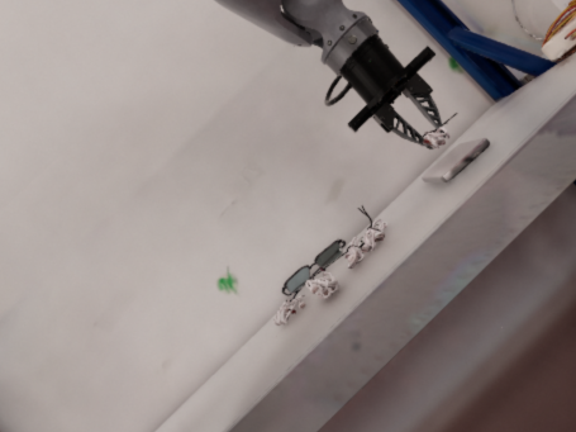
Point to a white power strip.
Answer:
[574, 32]

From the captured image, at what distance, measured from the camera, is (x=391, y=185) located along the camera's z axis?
33.03 inches

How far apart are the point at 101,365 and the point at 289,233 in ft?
1.353

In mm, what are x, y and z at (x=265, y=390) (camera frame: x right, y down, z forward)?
(-22, 168, 420)

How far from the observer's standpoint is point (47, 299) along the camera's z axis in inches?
30.62

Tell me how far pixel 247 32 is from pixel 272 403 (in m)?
0.676

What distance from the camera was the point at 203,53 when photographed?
839mm

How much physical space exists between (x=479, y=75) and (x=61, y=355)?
0.897m

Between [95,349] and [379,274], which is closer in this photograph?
[379,274]

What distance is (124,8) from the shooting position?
838 mm

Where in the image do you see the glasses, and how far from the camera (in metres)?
[295,285], 0.752 metres

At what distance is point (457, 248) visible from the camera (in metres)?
0.434

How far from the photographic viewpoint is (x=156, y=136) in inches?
32.36

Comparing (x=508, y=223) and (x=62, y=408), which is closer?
(x=508, y=223)

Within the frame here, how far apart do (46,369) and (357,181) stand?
2.150 feet

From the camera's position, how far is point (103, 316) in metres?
0.782

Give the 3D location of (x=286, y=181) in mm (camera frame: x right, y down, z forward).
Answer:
(-3, -61, 828)

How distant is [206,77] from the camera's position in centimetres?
83.6

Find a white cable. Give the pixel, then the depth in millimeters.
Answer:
(325, 295), 538 millimeters

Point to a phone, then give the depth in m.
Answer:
(474,150), 0.564 m

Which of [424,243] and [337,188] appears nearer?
[424,243]
